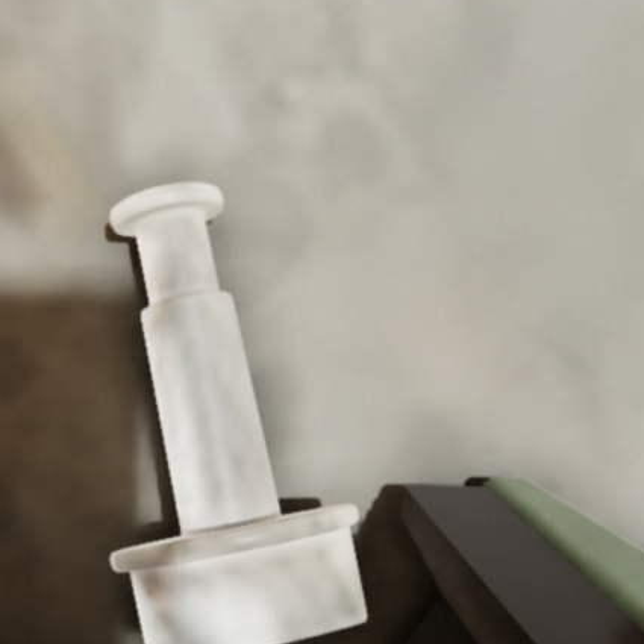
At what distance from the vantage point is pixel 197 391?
0.287ft

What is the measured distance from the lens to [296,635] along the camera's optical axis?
0.08 metres

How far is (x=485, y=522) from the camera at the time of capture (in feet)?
0.29

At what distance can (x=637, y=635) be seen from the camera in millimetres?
65

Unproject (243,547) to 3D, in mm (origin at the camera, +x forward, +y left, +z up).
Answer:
(79, 6, -17)

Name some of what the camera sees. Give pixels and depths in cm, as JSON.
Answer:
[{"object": "small white cutter", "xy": [238, 568], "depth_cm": 8.2}]

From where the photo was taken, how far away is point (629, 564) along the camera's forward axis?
0.249 ft

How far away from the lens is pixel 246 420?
0.09 metres

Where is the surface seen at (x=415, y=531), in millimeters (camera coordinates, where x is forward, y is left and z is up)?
(93, -8, -19)

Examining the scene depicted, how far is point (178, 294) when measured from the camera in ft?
0.29

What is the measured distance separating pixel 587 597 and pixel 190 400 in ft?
0.12

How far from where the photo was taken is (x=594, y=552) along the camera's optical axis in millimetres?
78
